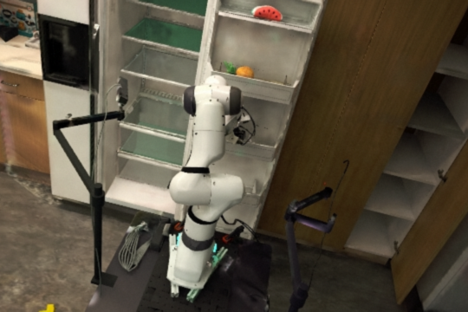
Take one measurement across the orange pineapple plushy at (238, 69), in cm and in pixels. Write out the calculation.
Real span ≈ 13.3 cm
Endpoints: (226, 66), (253, 74)
Apparent span = √((253 − 226)² + (74 − 66)²) = 28 px
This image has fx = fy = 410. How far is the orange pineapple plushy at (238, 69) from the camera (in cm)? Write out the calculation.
Distance from the camera = focal length × real span ÷ apparent span = 410 × 13.3 ÷ 28 = 194.8 cm
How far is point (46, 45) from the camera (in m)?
2.075
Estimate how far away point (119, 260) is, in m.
1.530
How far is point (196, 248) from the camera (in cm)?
143.0
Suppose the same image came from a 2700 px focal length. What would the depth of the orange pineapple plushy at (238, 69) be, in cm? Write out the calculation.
Distance from the camera = focal length × real span ÷ apparent span = 2700 × 13.3 ÷ 28 = 1282.5 cm
